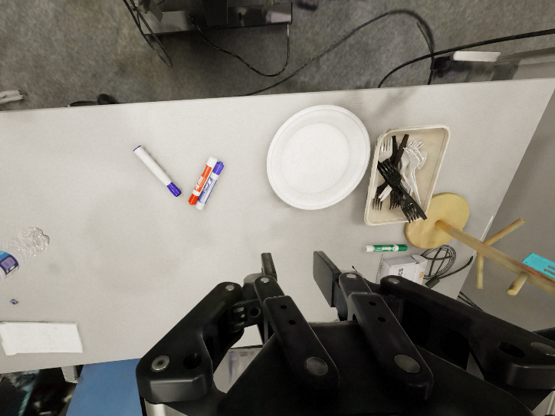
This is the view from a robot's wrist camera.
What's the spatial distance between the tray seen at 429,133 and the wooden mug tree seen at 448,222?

10.5 in

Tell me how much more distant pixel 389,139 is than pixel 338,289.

16.7 in

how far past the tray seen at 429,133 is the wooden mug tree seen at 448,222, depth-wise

5.0 in

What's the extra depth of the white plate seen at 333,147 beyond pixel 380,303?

17.2 in

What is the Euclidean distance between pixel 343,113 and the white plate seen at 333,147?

2.9 in

